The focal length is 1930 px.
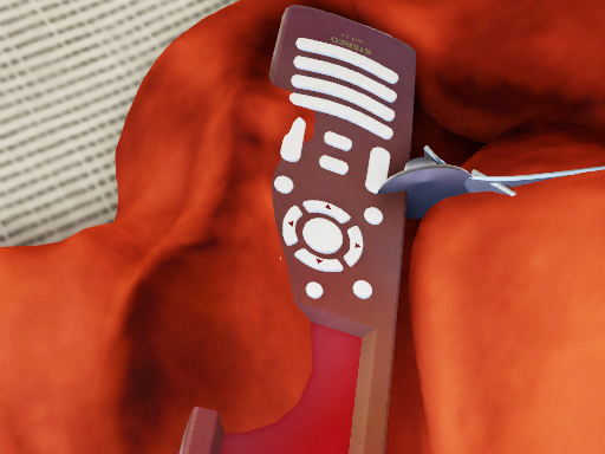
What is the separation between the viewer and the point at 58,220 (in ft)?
2.101

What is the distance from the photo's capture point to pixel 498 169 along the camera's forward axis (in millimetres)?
634

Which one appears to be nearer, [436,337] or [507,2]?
[436,337]

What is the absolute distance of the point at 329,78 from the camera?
2.124ft

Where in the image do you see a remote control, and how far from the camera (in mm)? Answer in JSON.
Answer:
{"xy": [342, 271], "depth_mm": 597}

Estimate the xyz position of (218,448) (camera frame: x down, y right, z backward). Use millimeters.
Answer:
(62, -24, -542)

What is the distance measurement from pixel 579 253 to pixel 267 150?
0.104 metres

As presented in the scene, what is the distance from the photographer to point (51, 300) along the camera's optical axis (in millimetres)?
570

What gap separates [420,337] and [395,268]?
2.5 cm

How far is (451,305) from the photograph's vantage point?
0.606 m

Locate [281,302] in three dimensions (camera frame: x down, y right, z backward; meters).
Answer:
(0.022, -0.006, -0.577)

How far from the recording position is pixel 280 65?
2.108 feet

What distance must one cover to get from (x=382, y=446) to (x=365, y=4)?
7.59 inches

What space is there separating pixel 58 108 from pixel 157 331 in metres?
0.133

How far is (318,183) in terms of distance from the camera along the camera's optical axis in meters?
0.615

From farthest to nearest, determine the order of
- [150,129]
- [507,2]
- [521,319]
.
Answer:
[507,2]
[150,129]
[521,319]

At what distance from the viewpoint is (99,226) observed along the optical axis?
604 millimetres

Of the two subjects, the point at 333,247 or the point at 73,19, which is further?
the point at 73,19
